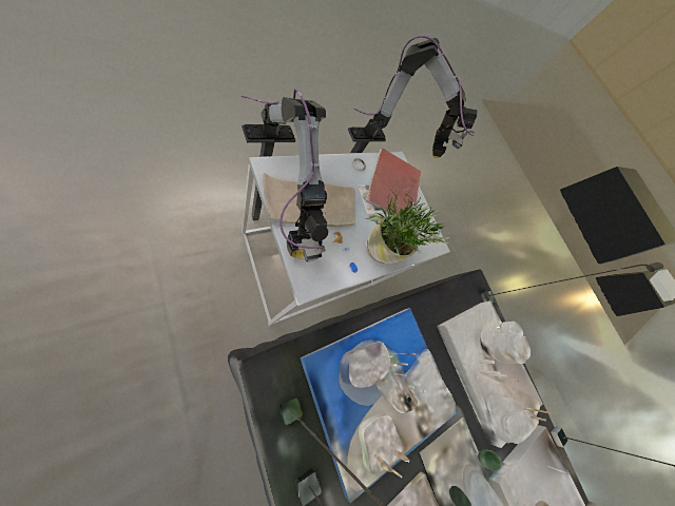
Next, the distance between the blue rectangular board at (380, 404) and the green plant at (382, 241). Report lengths in cm. Leave out the unit.

55.9

Find the depth of the spot at (349, 338). Report lengths in cm. Leave out the unit.

87.1

State how much farther from the camera the spot at (332, 186) is than the blue rectangular board at (380, 404). Report lengths in cm. Leave out the unit.

24.4

quick q: the white model at (489, 343) farther from cam than the lamp at (305, 482)? (yes/no)

yes

What depth would a depth sensor at the camera report for the green plant at (382, 241) (cm)? Leave out the unit.

89.3

I need the actual distance from the lamp at (305, 482) to the white model at (489, 343), not the on-screen one. Report lengths in cm. Leave out the unit.

84.9

